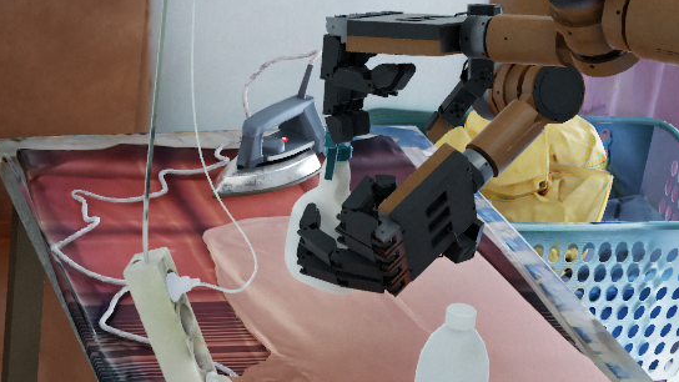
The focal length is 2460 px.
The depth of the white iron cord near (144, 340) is 2.95 meters.
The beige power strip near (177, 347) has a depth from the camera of 2.77 meters.
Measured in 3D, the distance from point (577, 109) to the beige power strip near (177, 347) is 0.55 meters.
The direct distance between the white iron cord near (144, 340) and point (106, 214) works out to 0.39 meters.
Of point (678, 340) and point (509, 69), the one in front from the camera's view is point (509, 69).
